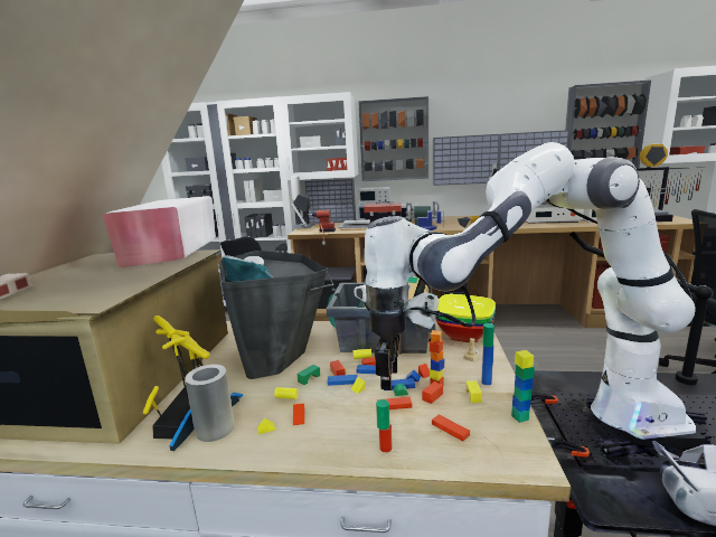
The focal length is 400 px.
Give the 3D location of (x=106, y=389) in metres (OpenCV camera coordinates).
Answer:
(-0.588, 0.284, 0.931)

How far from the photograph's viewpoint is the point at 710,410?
1.125 m

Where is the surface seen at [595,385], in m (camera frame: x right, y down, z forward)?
(0.769, 0.378, 1.287)

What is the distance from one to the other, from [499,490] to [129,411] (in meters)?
0.891

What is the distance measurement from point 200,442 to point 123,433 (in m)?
0.200

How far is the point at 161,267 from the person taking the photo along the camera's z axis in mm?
1254

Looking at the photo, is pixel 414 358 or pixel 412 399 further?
pixel 414 358

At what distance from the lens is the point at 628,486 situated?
90.5 centimetres

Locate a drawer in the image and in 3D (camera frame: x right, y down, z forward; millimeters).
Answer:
(83, 495), at (-659, 543, 954)

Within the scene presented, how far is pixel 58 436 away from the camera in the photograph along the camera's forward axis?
0.986 m

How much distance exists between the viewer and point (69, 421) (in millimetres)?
966

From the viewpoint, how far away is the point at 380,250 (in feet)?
2.486

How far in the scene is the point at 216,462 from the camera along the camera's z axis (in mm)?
895

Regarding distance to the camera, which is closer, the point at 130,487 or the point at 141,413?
the point at 130,487

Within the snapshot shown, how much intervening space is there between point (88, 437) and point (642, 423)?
1365mm

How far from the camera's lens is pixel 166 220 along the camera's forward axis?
51.08 inches

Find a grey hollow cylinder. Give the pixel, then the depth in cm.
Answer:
(213, 389), 93.4 cm

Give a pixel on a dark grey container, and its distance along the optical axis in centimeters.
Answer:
(293,298), 121.6 centimeters

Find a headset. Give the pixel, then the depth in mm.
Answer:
(698, 483), 802 mm

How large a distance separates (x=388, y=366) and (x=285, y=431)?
1.234ft

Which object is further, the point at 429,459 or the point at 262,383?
the point at 262,383
